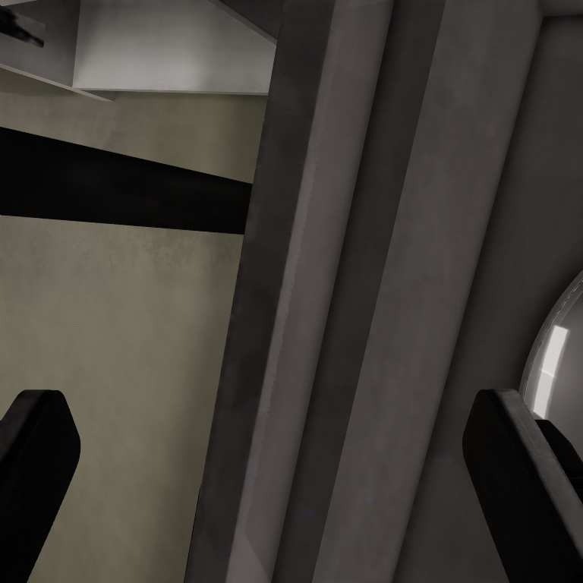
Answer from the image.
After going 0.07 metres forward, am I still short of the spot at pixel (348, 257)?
no
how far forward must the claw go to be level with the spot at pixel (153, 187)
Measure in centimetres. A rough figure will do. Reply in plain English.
The approach depth from the fingertips to the spot at pixel (153, 187) is about 24 centimetres.
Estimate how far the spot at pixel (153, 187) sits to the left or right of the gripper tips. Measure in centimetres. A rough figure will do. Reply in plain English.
The left-right offset of the spot at pixel (153, 187) with respect to the end effector is 10 centimetres to the left.
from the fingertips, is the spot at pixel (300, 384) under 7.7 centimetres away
yes
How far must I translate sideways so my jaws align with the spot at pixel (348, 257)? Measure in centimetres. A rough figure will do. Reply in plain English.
Measured sideways from the fingers, the position of the spot at pixel (348, 257) is 2 centimetres to the right.
